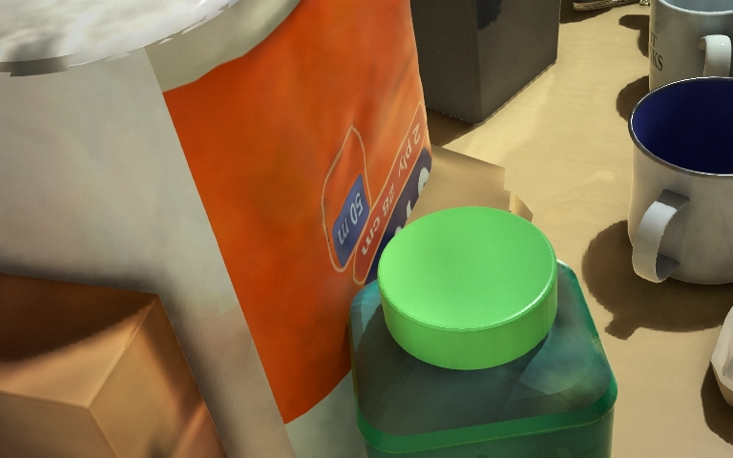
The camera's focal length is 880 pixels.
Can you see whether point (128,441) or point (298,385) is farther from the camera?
Point (298,385).
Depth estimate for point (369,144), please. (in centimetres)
Roughly 33.0 cm.
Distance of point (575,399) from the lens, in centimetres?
Roughly 28.0 cm.
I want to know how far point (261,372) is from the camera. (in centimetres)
Roughly 30.6 cm.
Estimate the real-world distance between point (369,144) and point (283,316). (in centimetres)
Roughly 7.5 cm.
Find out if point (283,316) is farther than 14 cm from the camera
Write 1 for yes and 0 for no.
1
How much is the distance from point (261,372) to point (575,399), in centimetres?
Roughly 10.6 cm.
